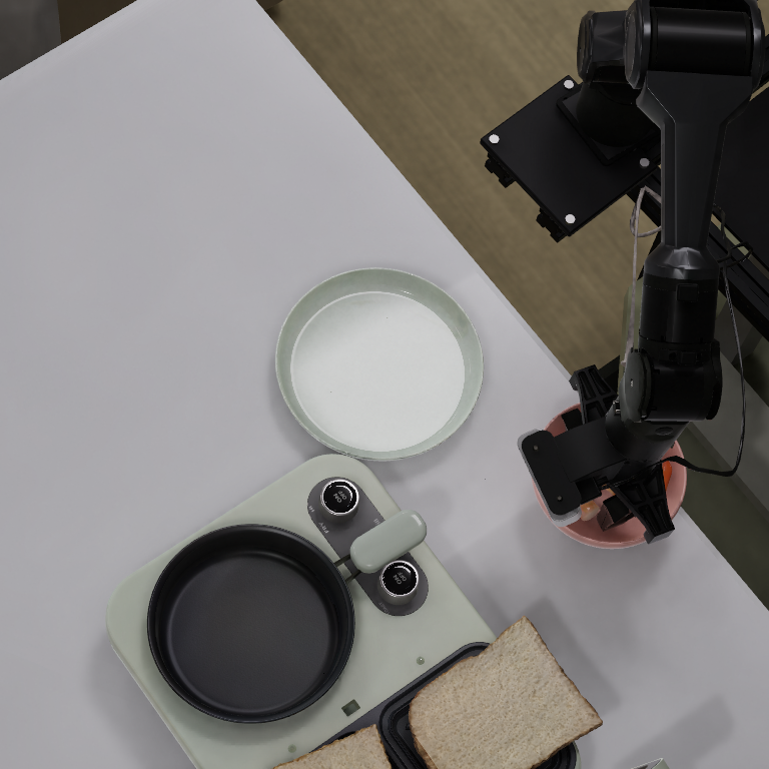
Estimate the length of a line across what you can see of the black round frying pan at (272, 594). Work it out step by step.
True size ~ 15.1 cm
Endpoints: (282, 528), (298, 712)
Size in pixels = sqrt((298 - 282)**2 + (712 - 528)**2) = 185 px
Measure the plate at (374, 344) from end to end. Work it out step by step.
True size ~ 18.1 cm
Endpoints: (275, 363), (483, 363)
Size in pixels = 483 - 275 = 208 px
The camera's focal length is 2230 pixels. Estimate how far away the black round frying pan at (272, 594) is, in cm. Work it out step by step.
Distance = focal length * true size / size in pixels = 2230 * 15.1 / 185 = 182.0 cm
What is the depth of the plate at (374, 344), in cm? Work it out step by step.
Distance = focal length * true size / size in pixels = 2230 * 18.1 / 208 = 194.1 cm
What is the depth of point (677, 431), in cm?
172.3
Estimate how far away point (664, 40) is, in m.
1.637
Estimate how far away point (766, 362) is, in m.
2.469
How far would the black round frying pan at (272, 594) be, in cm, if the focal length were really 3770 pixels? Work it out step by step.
Distance = focal length * true size / size in pixels = 3770 * 15.1 / 185 = 307.7 cm
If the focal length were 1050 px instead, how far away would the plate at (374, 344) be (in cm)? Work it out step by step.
Distance = focal length * true size / size in pixels = 1050 * 18.1 / 208 = 91.4 cm
